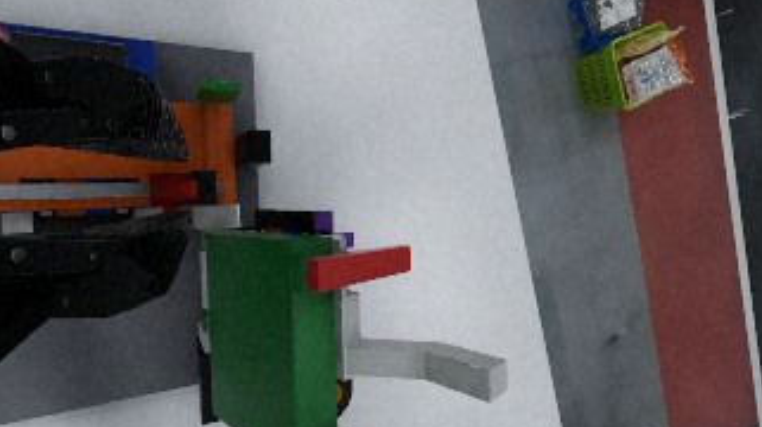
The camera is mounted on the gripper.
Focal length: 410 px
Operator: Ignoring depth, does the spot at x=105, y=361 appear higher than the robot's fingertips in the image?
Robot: No.
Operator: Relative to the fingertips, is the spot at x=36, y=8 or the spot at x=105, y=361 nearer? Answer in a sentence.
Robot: Given the spot at x=36, y=8 and the spot at x=105, y=361, the closer one to the gripper is the spot at x=105, y=361.
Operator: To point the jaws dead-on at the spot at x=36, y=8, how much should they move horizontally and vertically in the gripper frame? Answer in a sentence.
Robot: In gripper coordinates, pointing the fingers straight at the spot at x=36, y=8 calls for a shift of 10.6 cm to the left and 10.5 cm up.
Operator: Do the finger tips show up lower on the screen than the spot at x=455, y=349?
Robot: No.
